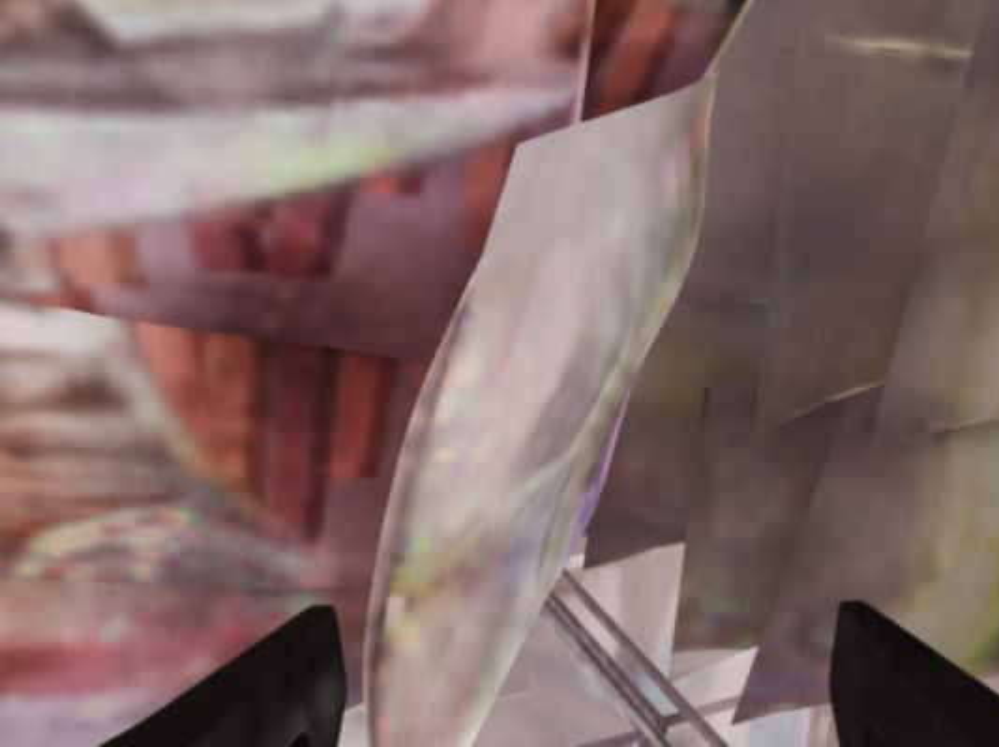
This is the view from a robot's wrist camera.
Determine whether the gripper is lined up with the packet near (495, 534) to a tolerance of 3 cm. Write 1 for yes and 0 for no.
1
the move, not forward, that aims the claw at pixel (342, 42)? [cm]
3.1 cm to the left and 6.7 cm up, then it's aligned.
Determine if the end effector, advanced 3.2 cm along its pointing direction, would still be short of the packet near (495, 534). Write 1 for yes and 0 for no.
0
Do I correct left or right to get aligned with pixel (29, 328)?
Easy: left.
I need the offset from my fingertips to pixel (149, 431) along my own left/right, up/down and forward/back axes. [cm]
6.7 cm to the left, 1.1 cm up and 3.5 cm forward to reach pixel (149, 431).
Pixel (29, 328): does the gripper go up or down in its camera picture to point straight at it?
It's up.
